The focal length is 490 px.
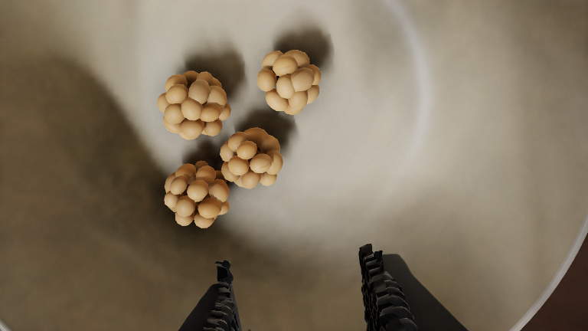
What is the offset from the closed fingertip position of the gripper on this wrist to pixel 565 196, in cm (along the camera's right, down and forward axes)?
(7.0, -1.7, 3.5)

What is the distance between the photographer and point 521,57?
14.1 centimetres

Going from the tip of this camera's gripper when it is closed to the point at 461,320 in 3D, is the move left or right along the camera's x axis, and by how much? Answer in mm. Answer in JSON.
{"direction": "right", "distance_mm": 48}

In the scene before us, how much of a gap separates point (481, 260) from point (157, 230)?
4.50 inches

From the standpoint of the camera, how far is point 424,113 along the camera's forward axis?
0.581 feet

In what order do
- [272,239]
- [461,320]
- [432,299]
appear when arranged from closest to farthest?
[432,299]
[461,320]
[272,239]

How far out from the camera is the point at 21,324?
133 mm

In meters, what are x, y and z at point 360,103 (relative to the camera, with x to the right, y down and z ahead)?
(0.024, -0.022, 0.177)

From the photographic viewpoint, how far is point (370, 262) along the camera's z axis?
80 mm

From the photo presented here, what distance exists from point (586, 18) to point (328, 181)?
100 millimetres

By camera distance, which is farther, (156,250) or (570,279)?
(570,279)

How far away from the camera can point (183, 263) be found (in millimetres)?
186

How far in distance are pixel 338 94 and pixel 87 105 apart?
0.284 ft

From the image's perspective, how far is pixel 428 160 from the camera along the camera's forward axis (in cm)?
18.0

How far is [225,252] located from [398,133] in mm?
80

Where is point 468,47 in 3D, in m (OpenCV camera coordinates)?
(0.056, -0.038, 0.159)

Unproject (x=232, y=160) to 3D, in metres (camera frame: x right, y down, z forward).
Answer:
(-0.020, -0.002, 0.162)

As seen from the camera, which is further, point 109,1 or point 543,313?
point 543,313

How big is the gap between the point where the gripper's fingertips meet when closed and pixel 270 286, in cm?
9.6

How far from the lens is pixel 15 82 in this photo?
143 millimetres

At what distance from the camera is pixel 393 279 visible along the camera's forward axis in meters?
0.077

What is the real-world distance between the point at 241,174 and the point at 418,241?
6.9cm

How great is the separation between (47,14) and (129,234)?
0.078 metres

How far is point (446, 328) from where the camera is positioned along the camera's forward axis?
0.208ft

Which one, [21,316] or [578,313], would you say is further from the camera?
[578,313]

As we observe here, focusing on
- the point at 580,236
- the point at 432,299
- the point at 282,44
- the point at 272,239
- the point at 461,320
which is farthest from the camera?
the point at 272,239

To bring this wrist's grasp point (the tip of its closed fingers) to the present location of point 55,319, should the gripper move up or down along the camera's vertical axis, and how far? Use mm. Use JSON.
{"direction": "down", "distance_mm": 19}
